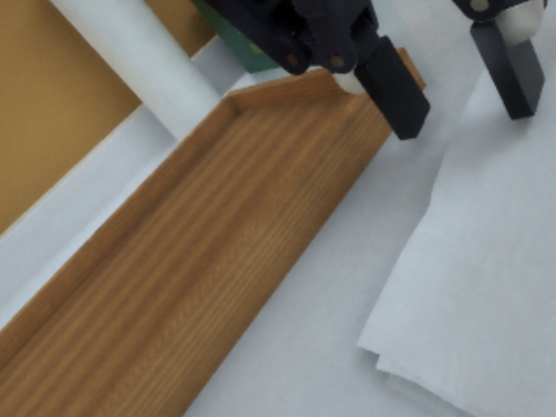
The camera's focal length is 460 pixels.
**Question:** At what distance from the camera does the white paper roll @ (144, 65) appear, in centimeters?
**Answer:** 39.1 centimeters

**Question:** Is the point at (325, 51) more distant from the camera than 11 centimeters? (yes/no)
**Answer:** yes

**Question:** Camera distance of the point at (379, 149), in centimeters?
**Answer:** 22.1 centimeters

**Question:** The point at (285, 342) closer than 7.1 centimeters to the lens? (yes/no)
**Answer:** no

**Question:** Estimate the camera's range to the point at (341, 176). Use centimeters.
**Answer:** 21.0 centimeters

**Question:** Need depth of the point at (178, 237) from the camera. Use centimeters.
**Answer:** 28.1 centimeters

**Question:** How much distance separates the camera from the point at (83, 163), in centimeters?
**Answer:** 44.8 centimeters

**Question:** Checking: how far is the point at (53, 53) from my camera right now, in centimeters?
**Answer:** 43.2 centimeters

